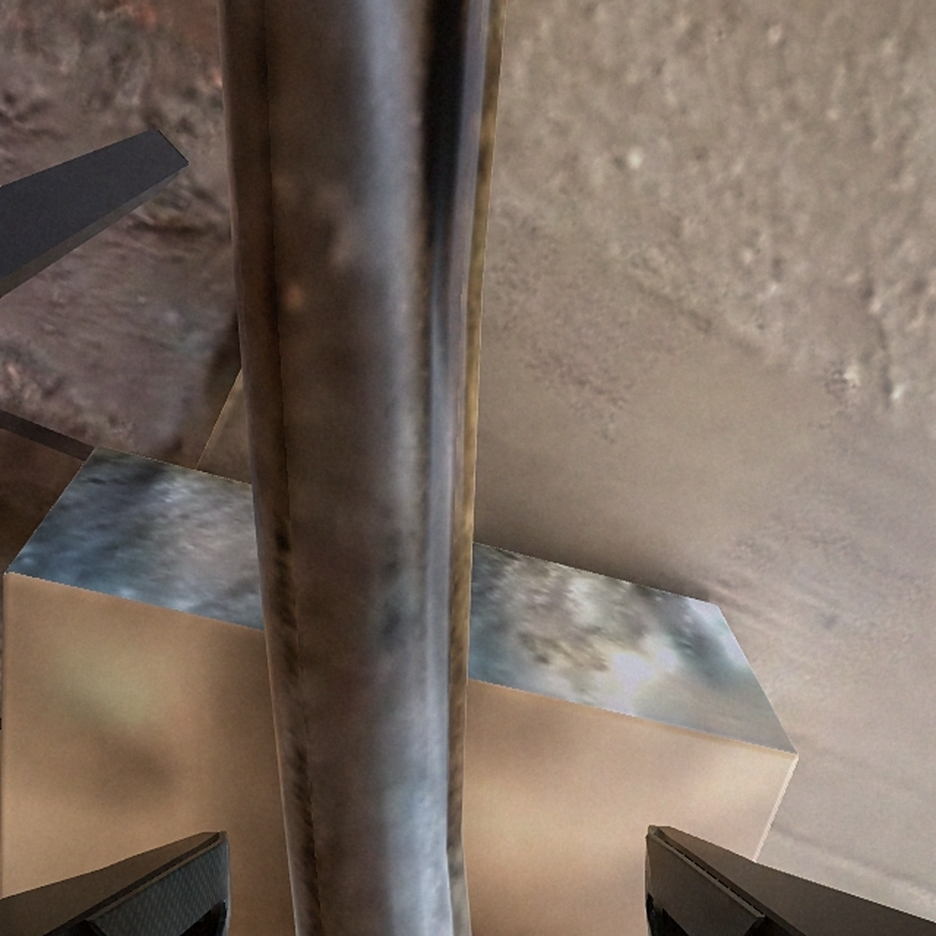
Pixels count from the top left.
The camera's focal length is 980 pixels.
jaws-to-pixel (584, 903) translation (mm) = right 26 / down 17 / forward 19
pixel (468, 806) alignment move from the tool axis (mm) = right 4 / up 6
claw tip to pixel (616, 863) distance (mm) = 37
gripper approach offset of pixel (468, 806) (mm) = 12
